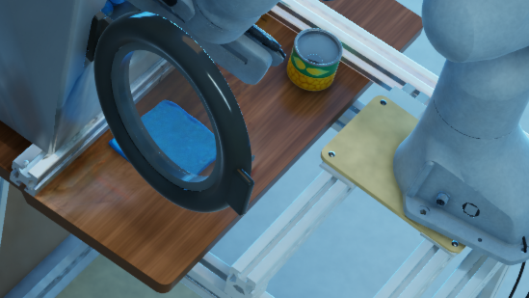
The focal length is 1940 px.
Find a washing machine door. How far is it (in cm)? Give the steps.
Location: (191, 146)
Opposite edges: (123, 15), (220, 210)
Size in the image = sqrt((220 - 123)^2 + (210 - 15)^2) = 218 px
Real size: about 24.4 cm
Distance = focal length * real size / size in the image = 1940 * 24.4 / 218 = 217.1 cm
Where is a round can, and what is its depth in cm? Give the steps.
Location: (295, 71)
Opposite edges: (288, 64), (333, 78)
Size in the image = sqrt((333 - 288)^2 + (78 - 64)^2) = 47 px
Real size: about 6.2 cm
Distance = focal length * real size / size in the image = 1940 * 6.2 / 47 = 255.9 cm
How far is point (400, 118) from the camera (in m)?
2.503
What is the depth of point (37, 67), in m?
2.262
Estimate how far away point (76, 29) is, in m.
2.190
